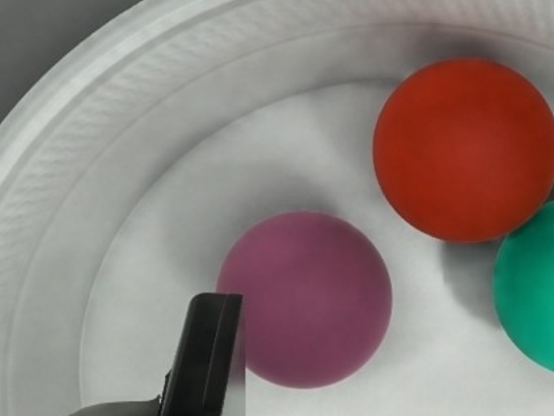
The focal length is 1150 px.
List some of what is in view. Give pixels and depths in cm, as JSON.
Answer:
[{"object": "red ball", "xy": [491, 140], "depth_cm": 22.8}, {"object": "mauve ball", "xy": [298, 258], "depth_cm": 24.4}]

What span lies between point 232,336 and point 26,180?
12.4 centimetres

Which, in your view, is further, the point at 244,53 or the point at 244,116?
the point at 244,116

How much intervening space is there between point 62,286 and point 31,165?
0.123ft

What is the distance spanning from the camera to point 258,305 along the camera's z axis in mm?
244

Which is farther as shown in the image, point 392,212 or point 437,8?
point 392,212

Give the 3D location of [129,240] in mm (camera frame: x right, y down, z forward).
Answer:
(-36, 8, 280)

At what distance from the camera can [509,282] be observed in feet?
0.81

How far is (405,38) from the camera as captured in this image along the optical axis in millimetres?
250

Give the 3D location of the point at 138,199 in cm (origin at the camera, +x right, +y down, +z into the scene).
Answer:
(-3.3, -0.2, 27.6)

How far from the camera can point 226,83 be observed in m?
0.26

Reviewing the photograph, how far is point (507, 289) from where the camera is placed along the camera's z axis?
0.25 meters

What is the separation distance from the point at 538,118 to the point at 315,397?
0.321 feet

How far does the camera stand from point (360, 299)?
0.24m

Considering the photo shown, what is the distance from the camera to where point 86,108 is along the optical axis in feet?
0.81

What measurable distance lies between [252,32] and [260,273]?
0.05m

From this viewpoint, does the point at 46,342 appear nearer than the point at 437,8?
No

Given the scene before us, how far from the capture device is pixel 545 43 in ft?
0.80
